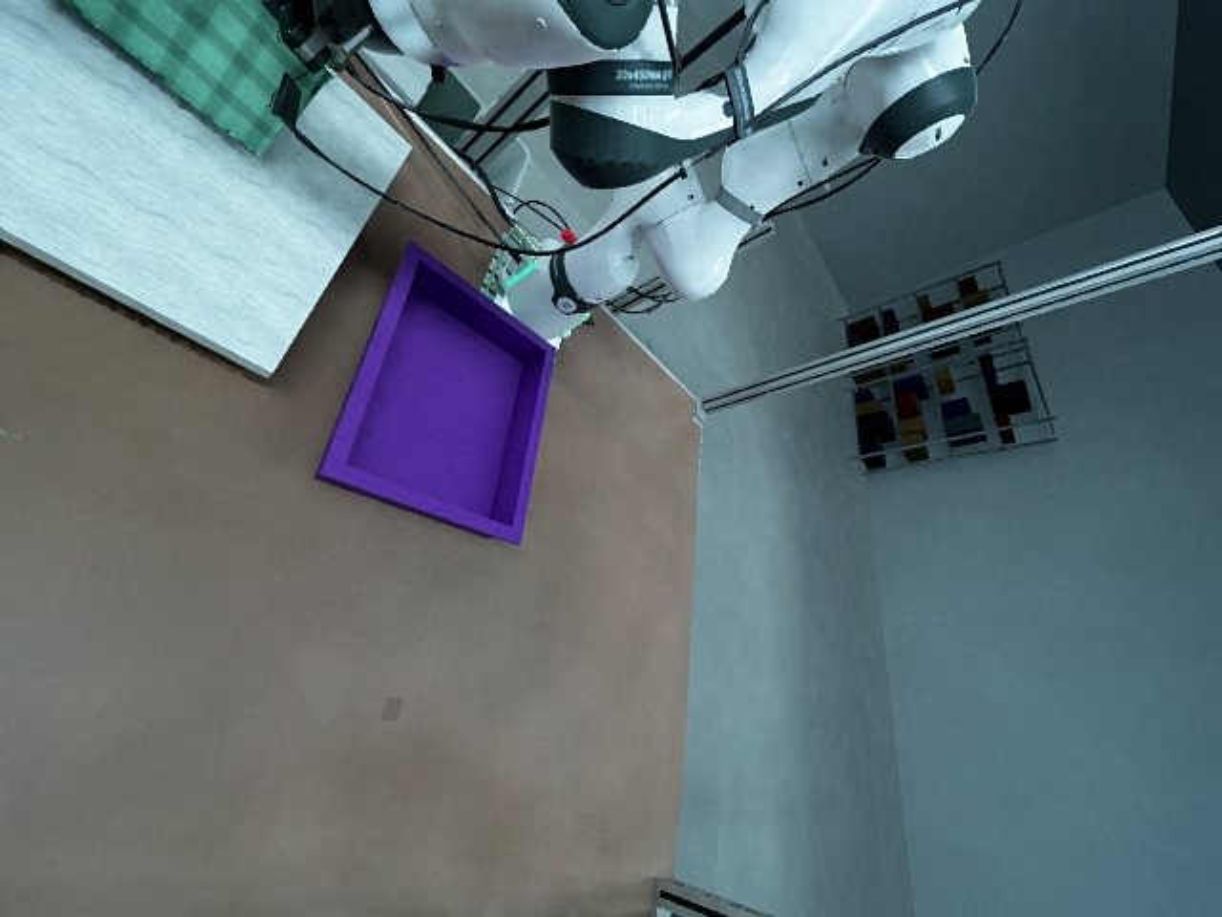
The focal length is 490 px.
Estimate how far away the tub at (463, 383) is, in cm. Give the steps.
Actual size ≈ 30.5 cm
Opposite edges: (360, 359), (541, 429)
Size in pixels = √((541 - 360)² + (429 - 359)²) = 194 px
Distance from the camera = focal length · actual size / size in pixels = 490 · 30.5 / 194 = 77.0 cm
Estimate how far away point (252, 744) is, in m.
0.53
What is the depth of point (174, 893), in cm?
46.3
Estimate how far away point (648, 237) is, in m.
0.77
